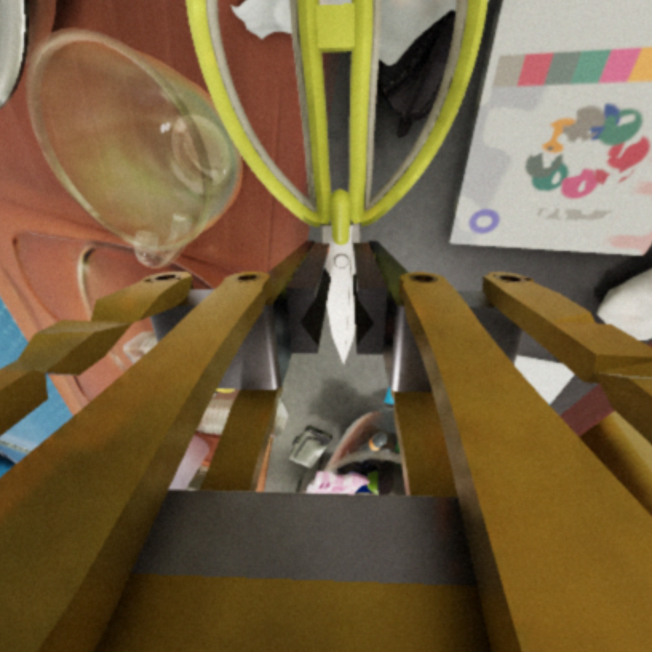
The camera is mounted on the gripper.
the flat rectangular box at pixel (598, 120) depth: 12.8 centimetres
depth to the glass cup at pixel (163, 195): 21.7 centimetres
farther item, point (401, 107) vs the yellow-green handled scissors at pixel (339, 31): Point (401, 107)
